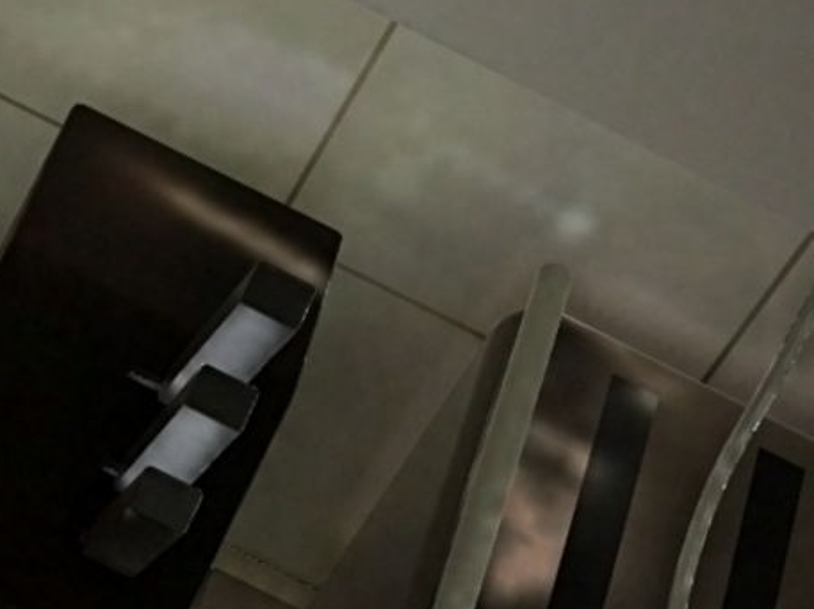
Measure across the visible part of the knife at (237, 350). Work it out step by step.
True size ≈ 2.1 cm
Opposite edges: (210, 318), (256, 372)
Size in the image = √((256 − 210)² + (372 − 318)²) = 71 px
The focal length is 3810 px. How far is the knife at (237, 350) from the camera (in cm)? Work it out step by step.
Depth = focal length × true size / size in the image = 3810 × 2.1 / 71 = 112.7 cm
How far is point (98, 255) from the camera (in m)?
1.186
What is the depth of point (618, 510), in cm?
122.3
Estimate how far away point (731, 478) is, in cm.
125.3
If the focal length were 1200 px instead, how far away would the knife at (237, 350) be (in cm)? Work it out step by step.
Depth = focal length × true size / size in the image = 1200 × 2.1 / 71 = 35.5 cm
